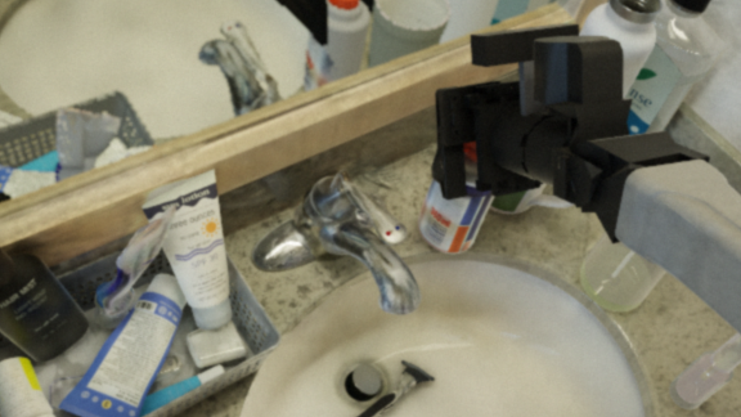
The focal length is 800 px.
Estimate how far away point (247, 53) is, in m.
0.66
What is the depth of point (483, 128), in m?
0.69
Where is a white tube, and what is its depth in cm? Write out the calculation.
Pixel: (194, 220)
Edge pixels: (176, 186), (228, 293)
Size in the image = sqrt((228 - 176)^2 + (293 - 186)^2) = 119 px
Physical size ≈ 11.1 cm
Depth = focal length * physical size / size in the image = 800 * 11.1 / 119 = 74.6 cm
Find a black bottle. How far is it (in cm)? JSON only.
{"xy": [30, 315], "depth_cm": 64.6}
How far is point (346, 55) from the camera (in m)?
0.75
